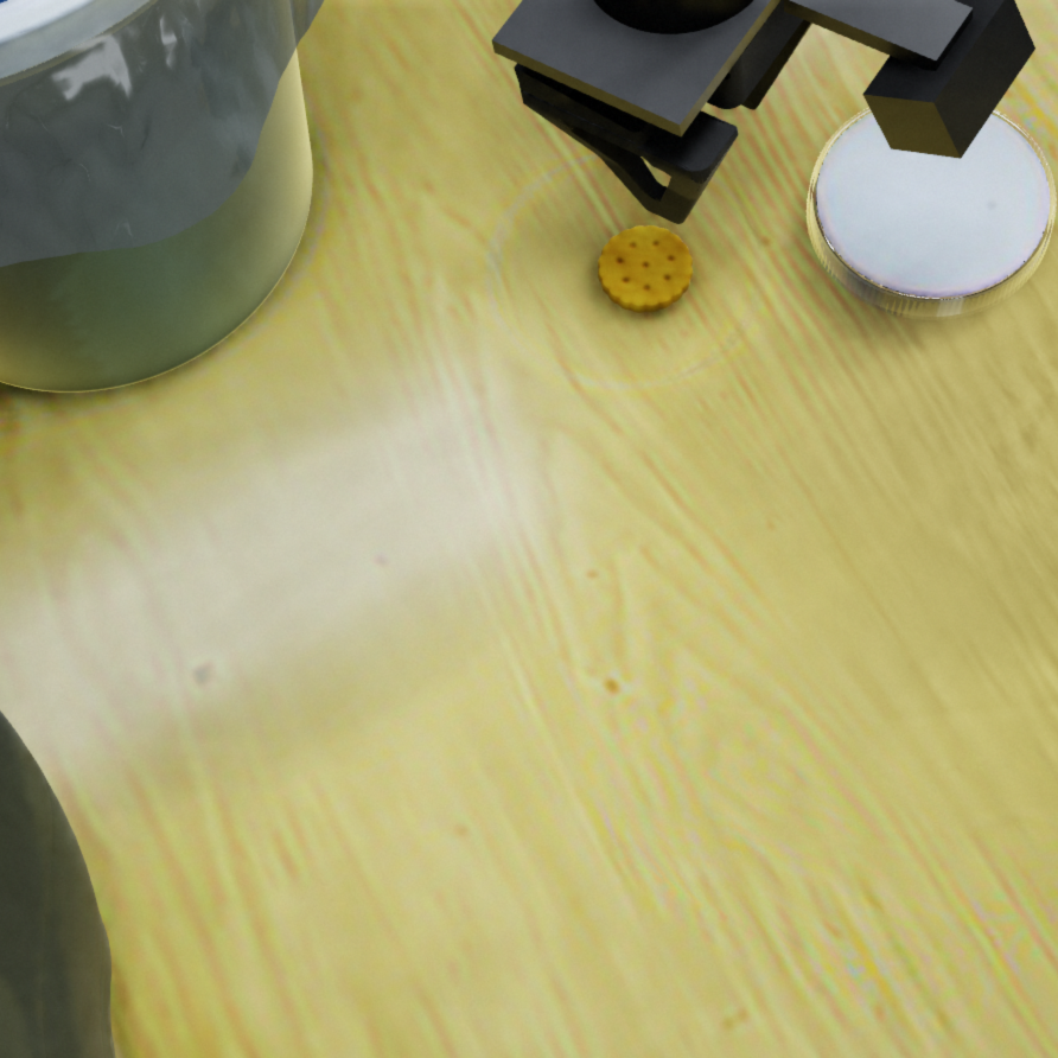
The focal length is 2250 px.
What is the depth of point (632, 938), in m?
0.729
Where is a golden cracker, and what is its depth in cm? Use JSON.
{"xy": [645, 276], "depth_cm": 81.5}
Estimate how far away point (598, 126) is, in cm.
67.4
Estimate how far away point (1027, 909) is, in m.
0.721
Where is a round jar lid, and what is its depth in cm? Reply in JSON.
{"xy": [909, 212], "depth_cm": 80.7}
